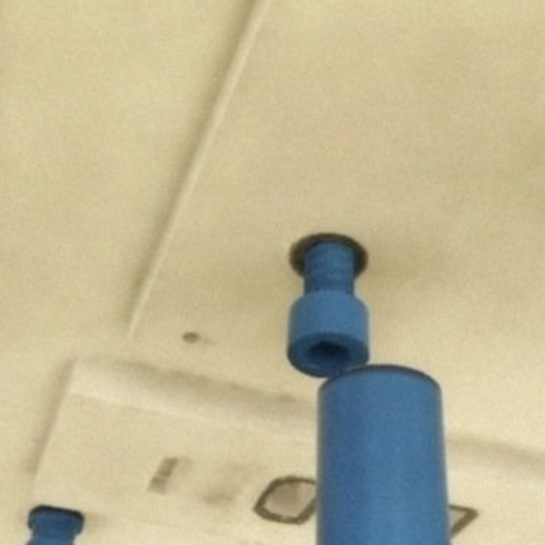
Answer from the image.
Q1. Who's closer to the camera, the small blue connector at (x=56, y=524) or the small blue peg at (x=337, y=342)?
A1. The small blue peg.

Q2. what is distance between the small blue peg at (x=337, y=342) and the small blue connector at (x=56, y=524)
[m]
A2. 0.13 m.

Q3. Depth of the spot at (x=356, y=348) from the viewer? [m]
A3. 0.15 m.

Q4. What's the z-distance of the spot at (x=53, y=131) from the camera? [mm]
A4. 154 mm.

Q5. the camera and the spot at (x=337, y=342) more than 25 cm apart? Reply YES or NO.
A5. NO.

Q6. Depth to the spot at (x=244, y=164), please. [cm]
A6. 15 cm.

